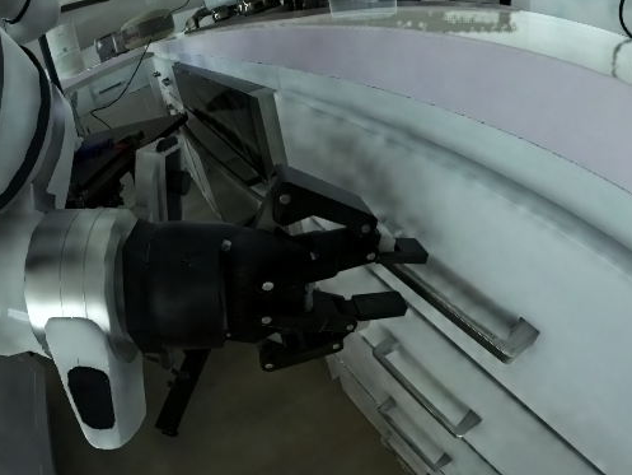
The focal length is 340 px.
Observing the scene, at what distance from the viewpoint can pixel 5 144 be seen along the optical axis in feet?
0.348

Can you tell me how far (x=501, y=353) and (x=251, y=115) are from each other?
0.398 m

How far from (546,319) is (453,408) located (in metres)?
0.213

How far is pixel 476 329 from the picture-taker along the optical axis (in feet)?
0.604

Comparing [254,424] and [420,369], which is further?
[254,424]

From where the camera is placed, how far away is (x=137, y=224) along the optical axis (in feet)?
0.554

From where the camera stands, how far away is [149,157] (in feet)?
0.658

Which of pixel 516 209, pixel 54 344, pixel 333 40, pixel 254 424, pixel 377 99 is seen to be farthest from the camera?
pixel 254 424

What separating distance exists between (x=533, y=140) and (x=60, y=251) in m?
0.215

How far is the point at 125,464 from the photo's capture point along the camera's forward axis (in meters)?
0.813

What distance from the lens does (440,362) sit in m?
0.300

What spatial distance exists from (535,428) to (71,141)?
15.82 inches

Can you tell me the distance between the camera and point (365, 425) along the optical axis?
0.845 m

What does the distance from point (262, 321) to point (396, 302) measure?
9.7 centimetres

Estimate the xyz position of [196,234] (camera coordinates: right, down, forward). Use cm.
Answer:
(-6.1, -0.2, 16.5)

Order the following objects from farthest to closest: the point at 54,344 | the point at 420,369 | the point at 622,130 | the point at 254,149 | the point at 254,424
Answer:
1. the point at 254,424
2. the point at 254,149
3. the point at 420,369
4. the point at 54,344
5. the point at 622,130

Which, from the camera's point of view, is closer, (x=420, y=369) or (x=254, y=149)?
(x=420, y=369)

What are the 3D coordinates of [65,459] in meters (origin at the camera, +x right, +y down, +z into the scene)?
(-0.948, 0.777, 0.815)

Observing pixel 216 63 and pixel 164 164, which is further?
pixel 216 63

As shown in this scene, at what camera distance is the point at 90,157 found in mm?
686

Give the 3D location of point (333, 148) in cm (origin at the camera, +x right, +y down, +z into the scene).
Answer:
(1.5, -8.0, 29.8)

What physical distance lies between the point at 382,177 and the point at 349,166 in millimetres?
45

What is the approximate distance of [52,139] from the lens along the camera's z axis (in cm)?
15.0
